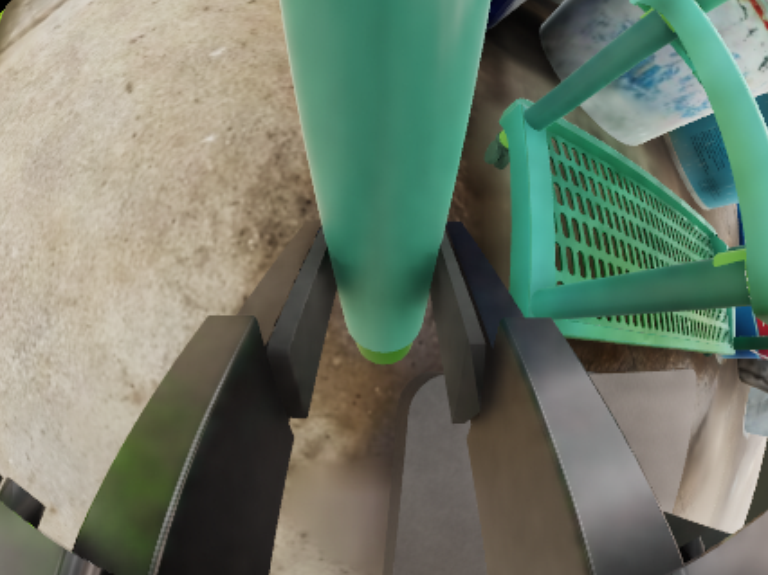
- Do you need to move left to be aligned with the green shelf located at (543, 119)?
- No.
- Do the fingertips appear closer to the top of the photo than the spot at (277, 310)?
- Yes.
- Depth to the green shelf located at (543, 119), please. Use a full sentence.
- The estimated depth of the green shelf located at (543, 119) from the camera is 230 millimeters.
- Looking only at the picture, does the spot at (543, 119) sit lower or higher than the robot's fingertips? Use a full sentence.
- In the picture, the spot at (543, 119) appears higher than the robot's fingertips.
